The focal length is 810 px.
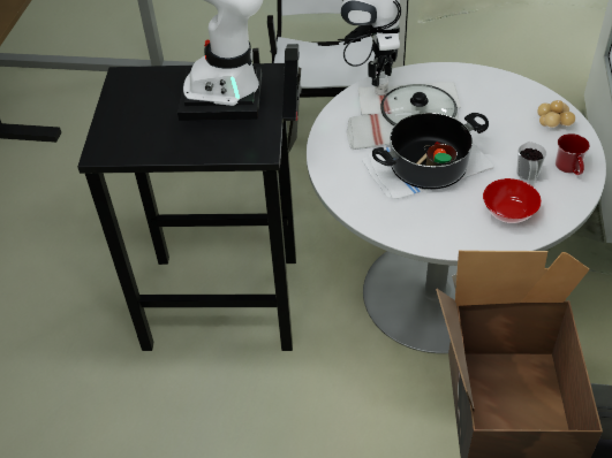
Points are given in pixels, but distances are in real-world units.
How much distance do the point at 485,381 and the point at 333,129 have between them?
933mm

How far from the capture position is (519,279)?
79.39 inches

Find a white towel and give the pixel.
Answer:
[387, 178]

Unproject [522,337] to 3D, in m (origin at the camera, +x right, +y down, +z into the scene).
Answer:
(0.582, 0.292, 2.214)

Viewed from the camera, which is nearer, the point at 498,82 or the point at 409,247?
the point at 409,247

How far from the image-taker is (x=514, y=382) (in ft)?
7.250

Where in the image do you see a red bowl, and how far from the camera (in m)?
(498, 193), 2.381 m

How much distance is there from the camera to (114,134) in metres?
2.361

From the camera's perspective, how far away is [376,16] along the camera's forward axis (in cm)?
249.0

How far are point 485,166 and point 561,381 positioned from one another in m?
0.680

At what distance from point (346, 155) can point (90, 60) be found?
6.894 ft

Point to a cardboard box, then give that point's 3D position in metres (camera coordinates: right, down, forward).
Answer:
[526,280], at (0.541, 0.126, 2.020)

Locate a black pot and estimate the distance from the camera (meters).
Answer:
(405, 140), 2.548 meters

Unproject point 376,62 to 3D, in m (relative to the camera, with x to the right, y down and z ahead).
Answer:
(0.226, -0.534, 2.611)

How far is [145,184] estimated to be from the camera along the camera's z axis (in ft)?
9.540

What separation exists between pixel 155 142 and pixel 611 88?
197.3cm

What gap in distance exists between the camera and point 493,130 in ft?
8.535

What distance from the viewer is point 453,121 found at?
248.8 centimetres

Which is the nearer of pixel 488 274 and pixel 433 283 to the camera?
pixel 488 274

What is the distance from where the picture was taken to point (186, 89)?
7.916 feet

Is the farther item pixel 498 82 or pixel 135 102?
pixel 498 82
